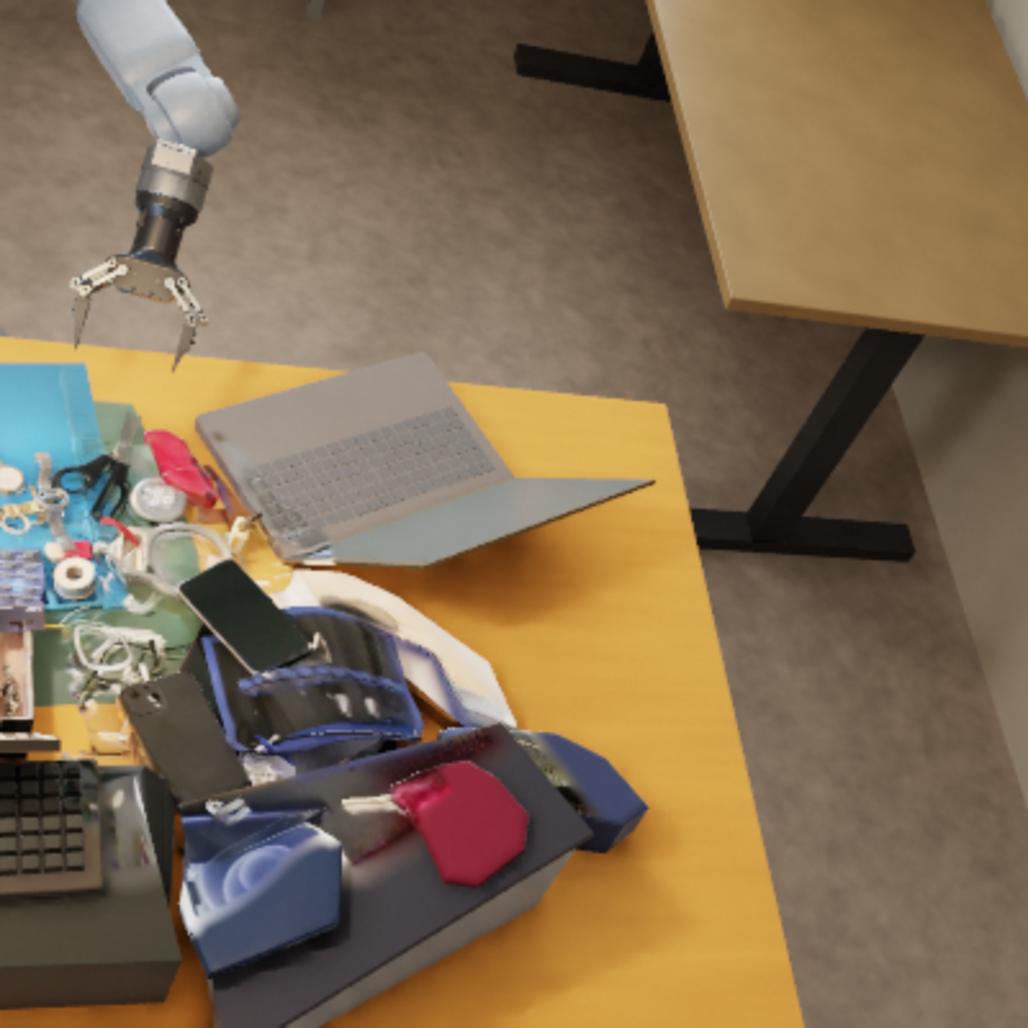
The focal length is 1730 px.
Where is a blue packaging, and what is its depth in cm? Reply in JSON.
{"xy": [258, 905], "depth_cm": 165.6}
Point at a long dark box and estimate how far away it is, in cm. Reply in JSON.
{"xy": [381, 882], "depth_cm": 171.4}
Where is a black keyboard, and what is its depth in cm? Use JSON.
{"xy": [16, 844], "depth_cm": 158.5}
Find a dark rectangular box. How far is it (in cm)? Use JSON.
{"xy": [127, 916], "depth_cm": 160.1}
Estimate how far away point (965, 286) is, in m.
2.856
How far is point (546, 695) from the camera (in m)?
2.053
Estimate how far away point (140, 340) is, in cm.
308.3
